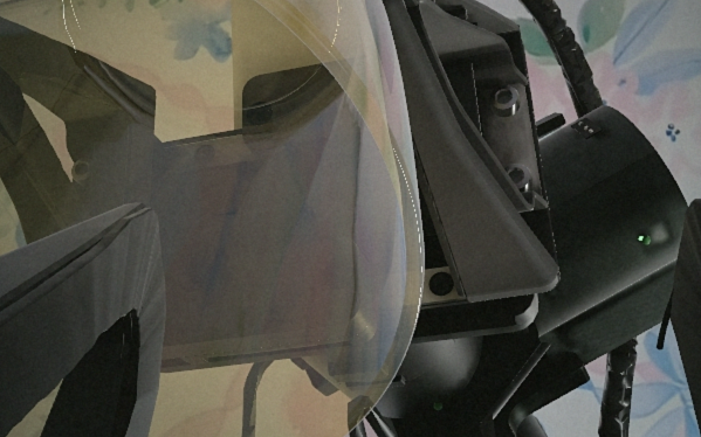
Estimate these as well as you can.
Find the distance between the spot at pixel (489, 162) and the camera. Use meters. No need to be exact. Depth: 0.18 m.
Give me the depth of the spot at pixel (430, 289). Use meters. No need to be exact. Approximately 0.22 m.
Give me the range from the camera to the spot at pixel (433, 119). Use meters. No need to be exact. 0.16 m.
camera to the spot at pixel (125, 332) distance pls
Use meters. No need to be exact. 0.10 m from the camera.
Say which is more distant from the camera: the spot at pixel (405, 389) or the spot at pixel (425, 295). The spot at pixel (405, 389).
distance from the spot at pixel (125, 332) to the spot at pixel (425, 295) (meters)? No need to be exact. Roughly 0.12 m in a straight line.
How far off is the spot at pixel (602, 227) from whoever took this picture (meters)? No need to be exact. Roughly 0.28 m.
